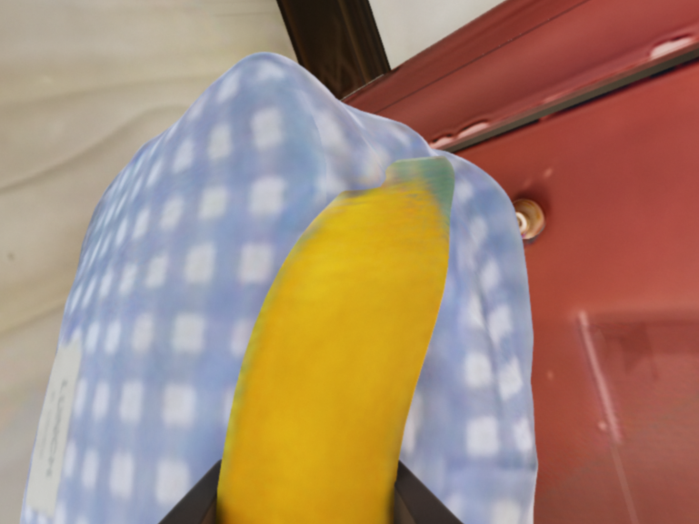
How far off is the spot at pixel (451, 174) from whoever took this picture?
Options: 9.3 cm | 21.1 cm | 31.9 cm | 14.0 cm
14.0 cm
Where along the depth axis is the spot at pixel (107, 444), counting from the camera?
Options: 6.3 cm | 9.4 cm | 14.0 cm | 4.2 cm
14.0 cm
What's the z-distance of the spot at pixel (119, 176) from the camera?
Options: 47.7 cm | 12.8 cm | 24.7 cm | 92.2 cm
24.7 cm
Say the depth of the spot at pixel (499, 263).
Options: 19.0 cm | 39.5 cm
19.0 cm
Tell which is farther away: the spot at pixel (246, 323) or the spot at pixel (128, 284).
Options: the spot at pixel (246, 323) | the spot at pixel (128, 284)
the spot at pixel (128, 284)
